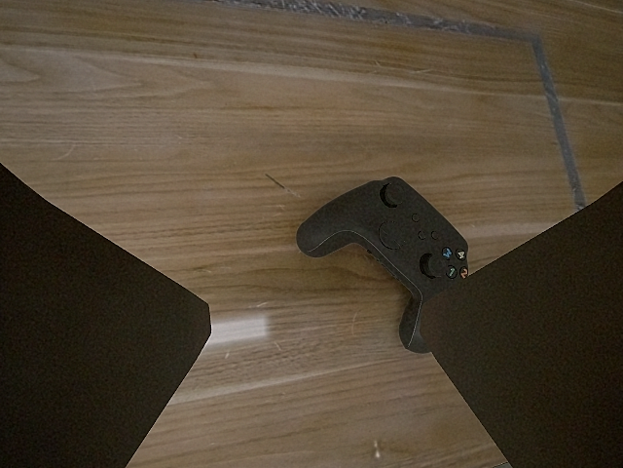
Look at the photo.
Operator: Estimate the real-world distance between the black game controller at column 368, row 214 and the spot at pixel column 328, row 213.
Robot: Approx. 3.2 centimeters
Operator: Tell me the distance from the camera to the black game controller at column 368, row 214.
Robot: Approx. 22.3 centimeters
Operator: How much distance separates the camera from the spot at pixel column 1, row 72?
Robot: Approx. 21.7 centimeters
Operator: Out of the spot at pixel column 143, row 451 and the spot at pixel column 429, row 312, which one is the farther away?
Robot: The spot at pixel column 143, row 451
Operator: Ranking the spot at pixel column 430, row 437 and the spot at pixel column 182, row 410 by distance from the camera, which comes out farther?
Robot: The spot at pixel column 430, row 437
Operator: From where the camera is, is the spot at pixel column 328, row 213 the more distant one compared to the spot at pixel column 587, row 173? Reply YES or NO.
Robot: NO
